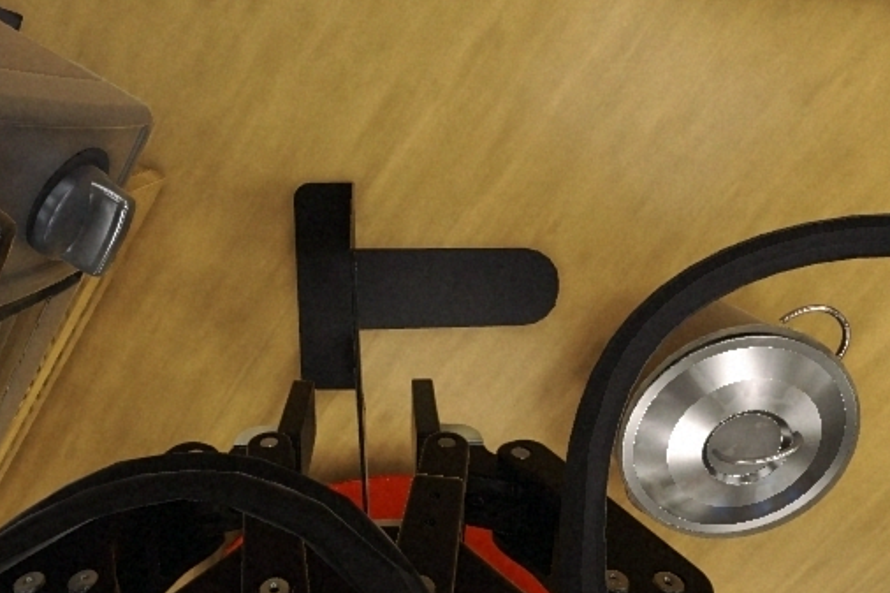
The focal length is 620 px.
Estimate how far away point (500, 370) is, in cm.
36.0
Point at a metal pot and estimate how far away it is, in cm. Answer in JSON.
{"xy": [702, 329], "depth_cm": 30.6}
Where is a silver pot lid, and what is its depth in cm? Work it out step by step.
Location: (732, 423)
Endpoints: (630, 489), (847, 380)
Size in pixels = √((847 - 630)² + (489 - 380)²) = 243 px
Physical size ≈ 11.7 cm
Depth = focal length · physical size / size in pixels = 620 · 11.7 / 243 = 29.9 cm
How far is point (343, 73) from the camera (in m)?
0.313
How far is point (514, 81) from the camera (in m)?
0.316
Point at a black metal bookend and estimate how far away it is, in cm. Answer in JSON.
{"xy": [451, 287], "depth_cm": 34.3}
